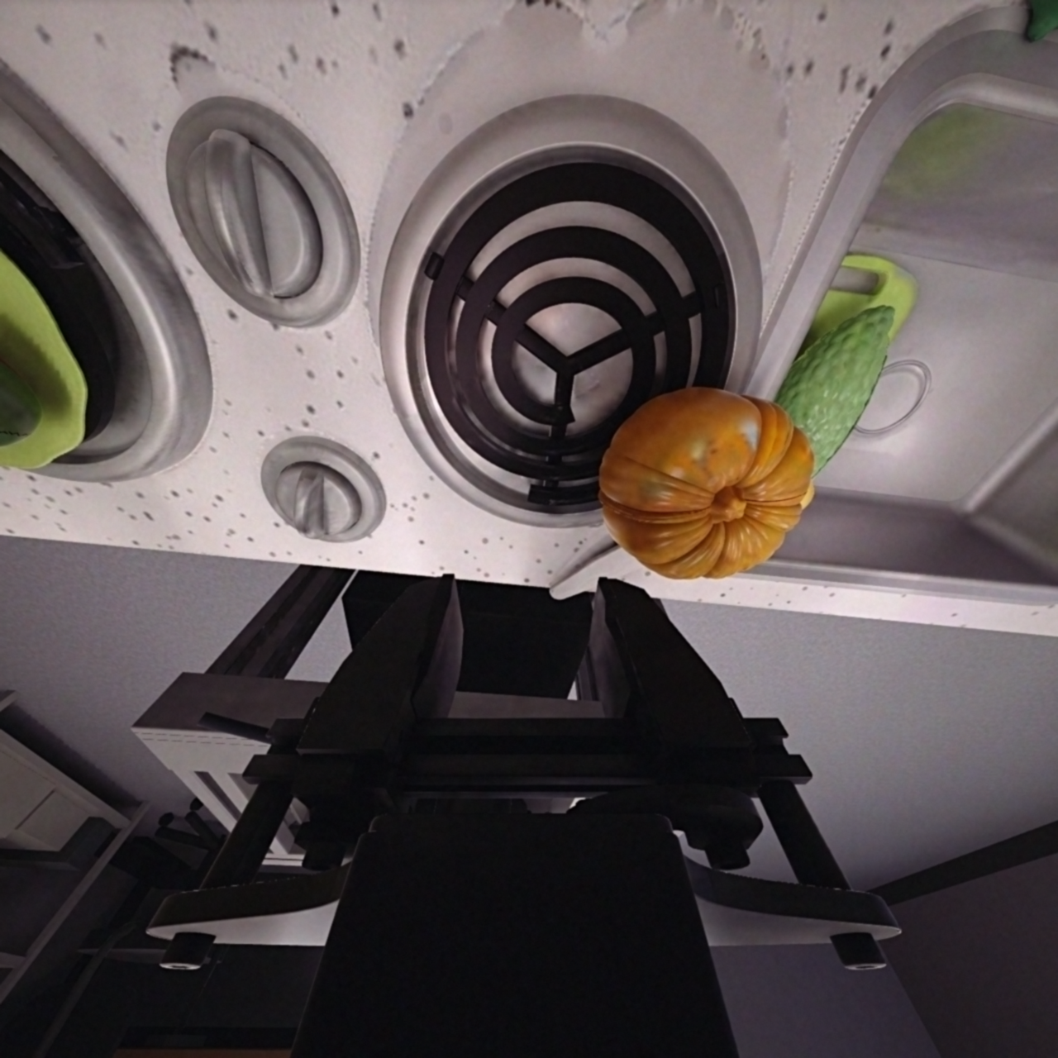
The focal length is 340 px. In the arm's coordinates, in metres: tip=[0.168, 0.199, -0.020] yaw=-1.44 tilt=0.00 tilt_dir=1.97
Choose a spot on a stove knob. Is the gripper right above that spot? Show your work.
Stove knob: pixel (241, 178)
Where the gripper would land: (528, 498)
Offset right in the image ≈ -0.077 m
Offset up in the image ≈ 0.104 m
Image right, in the arm's axes = (cos(yaw), sin(yaw)) = (cos(-1.44), sin(-1.44)) = (0.130, -0.991)
Image up, in the arm's axes = (-sin(yaw), cos(yaw)) = (0.991, 0.130)
Move = offset right × image right + offset up × image up = -0.077 × (0.130, -0.991) + 0.104 × (0.991, 0.130) = (0.093, 0.090) m
Target = tip + move = (0.168, 0.199) + (0.093, 0.090) = (0.261, 0.289) m
Distance to move = √(0.093² + 0.090²) = 0.129 m
Lined up (within 0.02 m)? 0.129 ≥ 0.02, so no
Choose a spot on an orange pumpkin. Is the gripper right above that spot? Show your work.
Orange pumpkin: pixel (661, 536)
Where the gripper would land: (528, 498)
Offset right in the image ≈ 0.039 m
Offset up in the image ≈ 0.019 m (measured parallel to the ground, though from here the point appears below the landing spot)
Image right, in the arm's axes = (cos(yaw), sin(yaw)) = (cos(-1.44), sin(-1.44)) = (0.130, -0.991)
Image up, in the arm's axes = (-sin(yaw), cos(yaw)) = (0.991, 0.130)
Move = offset right × image right + offset up × image up = 0.039 × (0.130, -0.991) + 0.019 × (0.991, 0.130) = (0.024, -0.036) m
Target = tip + move = (0.168, 0.199) + (0.024, -0.036) = (0.192, 0.163) m
Distance to move = √(0.024² + (-0.036)²) = 0.043 m
Lined up (within 0.02 m)? 0.043 ≥ 0.02, so no
